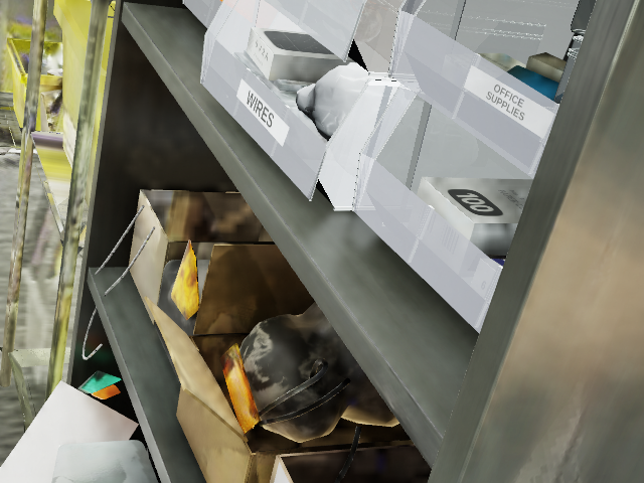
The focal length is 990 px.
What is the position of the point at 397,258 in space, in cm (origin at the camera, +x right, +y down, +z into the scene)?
(6.1, 1.3, 78.7)

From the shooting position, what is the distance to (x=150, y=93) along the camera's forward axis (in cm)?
133.8

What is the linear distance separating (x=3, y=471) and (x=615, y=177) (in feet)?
3.515

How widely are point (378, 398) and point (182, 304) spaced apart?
284 mm

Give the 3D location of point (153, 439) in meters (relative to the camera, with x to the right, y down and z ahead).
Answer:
(-0.194, 0.228, 1.136)

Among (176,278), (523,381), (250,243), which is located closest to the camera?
(523,381)

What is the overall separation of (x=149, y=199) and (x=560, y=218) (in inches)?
38.89

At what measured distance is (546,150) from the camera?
0.498 m

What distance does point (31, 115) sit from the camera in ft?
6.353

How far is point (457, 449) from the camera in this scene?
56.8 cm

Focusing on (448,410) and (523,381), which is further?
(448,410)

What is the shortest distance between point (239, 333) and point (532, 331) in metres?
0.677

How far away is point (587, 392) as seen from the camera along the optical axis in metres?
0.570

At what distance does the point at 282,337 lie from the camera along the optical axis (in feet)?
3.332

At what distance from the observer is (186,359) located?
39.45 inches

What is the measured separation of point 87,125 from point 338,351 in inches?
26.63

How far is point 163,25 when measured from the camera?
1.207m

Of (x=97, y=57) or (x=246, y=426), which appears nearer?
(x=246, y=426)

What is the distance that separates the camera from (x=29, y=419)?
201.7 cm

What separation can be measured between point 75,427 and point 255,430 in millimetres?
391

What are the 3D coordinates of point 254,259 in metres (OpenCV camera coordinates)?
(-0.076, 0.020, 1.104)

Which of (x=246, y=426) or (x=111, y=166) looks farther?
(x=111, y=166)

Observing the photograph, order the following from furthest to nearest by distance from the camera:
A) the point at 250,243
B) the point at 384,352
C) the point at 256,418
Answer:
the point at 250,243 → the point at 256,418 → the point at 384,352
